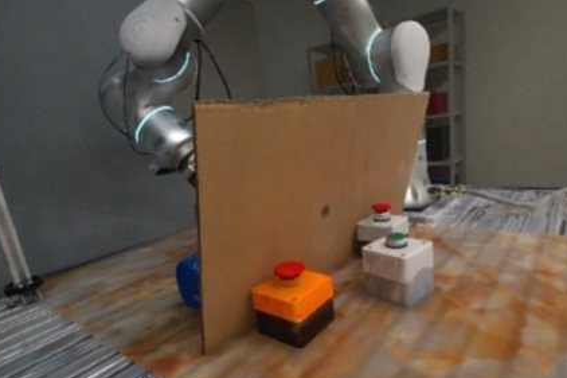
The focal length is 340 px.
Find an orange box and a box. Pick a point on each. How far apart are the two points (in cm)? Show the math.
Orange box: pixel (308, 299), depth: about 39.6 cm
Box: pixel (391, 272), depth: about 44.9 cm
Gap across the image: about 11.6 cm
Depth gap = 44.9 - 39.6 = 5.3 cm
Straight-line distance = sqrt(gap across the image^2 + depth gap^2) = sqrt(11.6^2 + 5.3^2) = 12.8 cm
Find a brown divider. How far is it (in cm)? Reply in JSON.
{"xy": [257, 183], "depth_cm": 37.8}
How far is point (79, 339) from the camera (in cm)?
48.6
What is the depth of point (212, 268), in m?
0.37
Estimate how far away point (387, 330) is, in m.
0.41
